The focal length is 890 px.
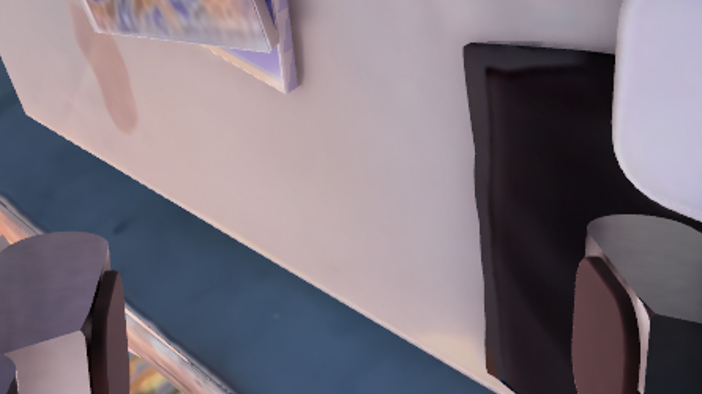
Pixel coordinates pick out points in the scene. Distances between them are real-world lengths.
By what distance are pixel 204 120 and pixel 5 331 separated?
0.309 meters

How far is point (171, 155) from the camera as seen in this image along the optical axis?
0.496 meters

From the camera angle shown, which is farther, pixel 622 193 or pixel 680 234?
pixel 622 193

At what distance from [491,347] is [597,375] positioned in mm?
184

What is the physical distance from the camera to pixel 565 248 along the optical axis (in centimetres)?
28.5

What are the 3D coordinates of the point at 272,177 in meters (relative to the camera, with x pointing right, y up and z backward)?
(-0.037, 0.009, -0.420)

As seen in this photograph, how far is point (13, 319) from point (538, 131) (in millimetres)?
172

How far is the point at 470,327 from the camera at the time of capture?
1.194 feet

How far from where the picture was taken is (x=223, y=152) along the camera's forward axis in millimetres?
444

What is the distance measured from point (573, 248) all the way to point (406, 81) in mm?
78

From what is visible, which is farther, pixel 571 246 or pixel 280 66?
pixel 280 66

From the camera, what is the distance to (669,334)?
5.72 inches

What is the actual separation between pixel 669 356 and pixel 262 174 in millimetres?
296

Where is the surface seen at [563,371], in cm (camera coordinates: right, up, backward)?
(7.4, -6.0, -32.1)

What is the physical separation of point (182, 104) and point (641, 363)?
1.100 feet

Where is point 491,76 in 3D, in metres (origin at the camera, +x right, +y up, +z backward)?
(0.042, 0.036, -0.271)

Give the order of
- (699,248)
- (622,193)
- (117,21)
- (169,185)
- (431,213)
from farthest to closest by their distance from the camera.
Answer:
(169,185) > (117,21) > (431,213) > (622,193) > (699,248)

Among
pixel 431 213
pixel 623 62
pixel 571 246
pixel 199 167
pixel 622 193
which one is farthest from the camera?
pixel 199 167

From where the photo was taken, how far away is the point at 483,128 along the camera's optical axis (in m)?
0.286

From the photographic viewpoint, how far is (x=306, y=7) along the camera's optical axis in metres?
0.325

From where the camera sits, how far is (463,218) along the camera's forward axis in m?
0.327

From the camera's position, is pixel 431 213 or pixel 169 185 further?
pixel 169 185

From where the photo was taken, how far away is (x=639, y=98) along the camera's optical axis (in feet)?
0.719
